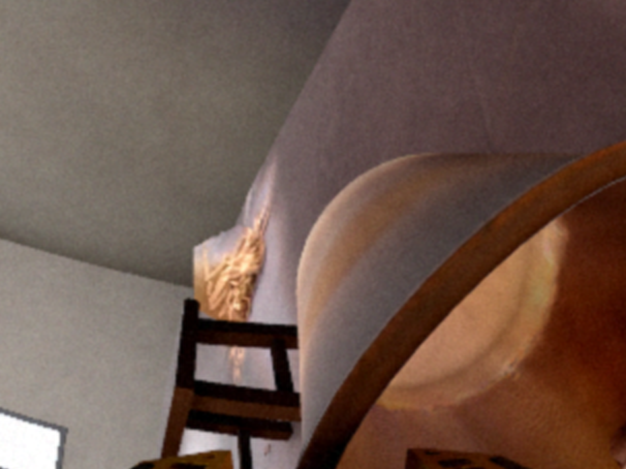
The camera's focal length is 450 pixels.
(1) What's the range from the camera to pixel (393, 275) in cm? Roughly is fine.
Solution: I'd say 14cm.
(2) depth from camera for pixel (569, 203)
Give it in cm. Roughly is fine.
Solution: 10cm, roughly.
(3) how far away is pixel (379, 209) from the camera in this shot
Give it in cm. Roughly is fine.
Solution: Depth: 21cm.
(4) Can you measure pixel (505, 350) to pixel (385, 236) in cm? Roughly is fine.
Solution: Around 25cm, point to point.
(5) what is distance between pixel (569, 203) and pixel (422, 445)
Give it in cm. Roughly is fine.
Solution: 26cm or so.
